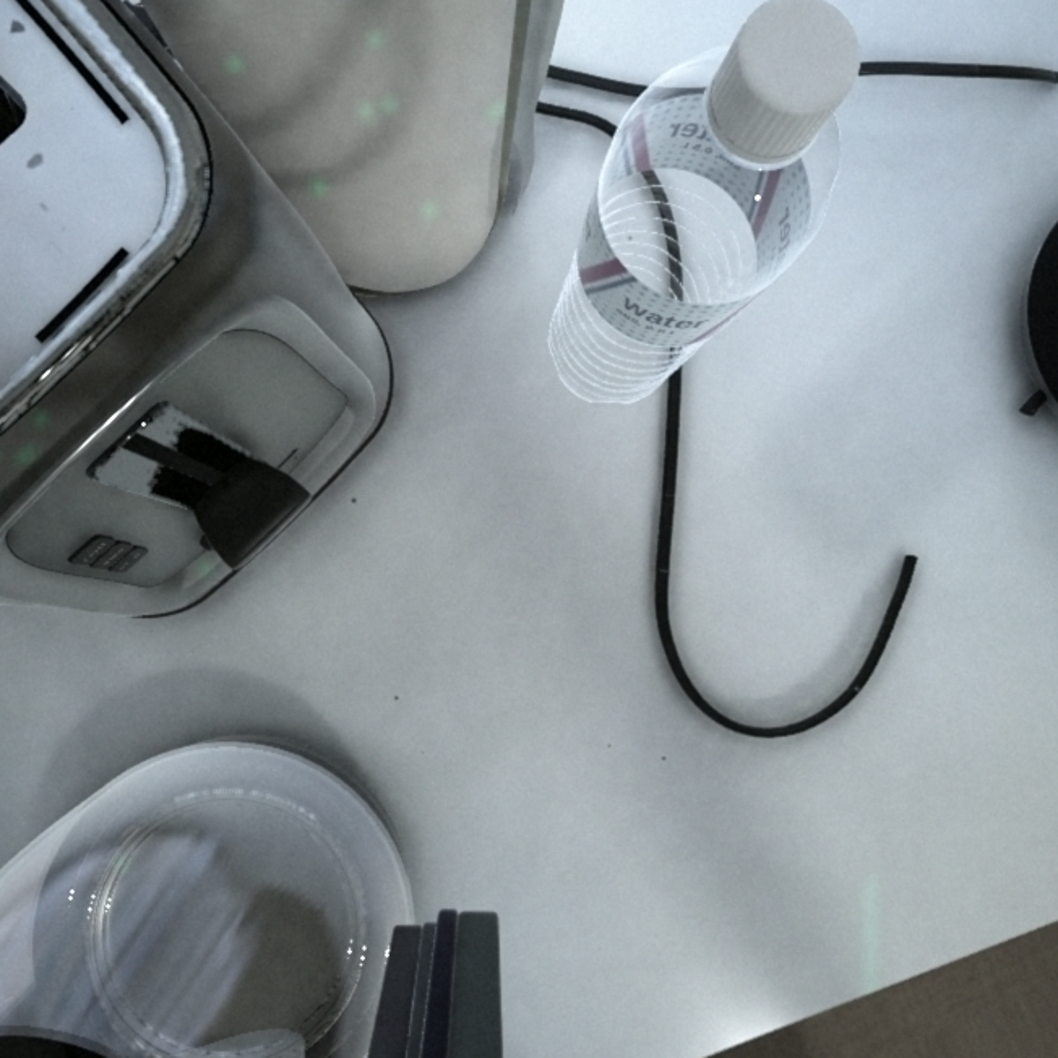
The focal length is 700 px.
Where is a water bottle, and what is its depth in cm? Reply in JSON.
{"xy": [716, 244], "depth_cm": 17.9}
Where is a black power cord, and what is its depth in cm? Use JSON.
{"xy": [778, 732], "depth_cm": 32.2}
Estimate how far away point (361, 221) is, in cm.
26.2
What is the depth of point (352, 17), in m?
0.162
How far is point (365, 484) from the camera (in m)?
0.335
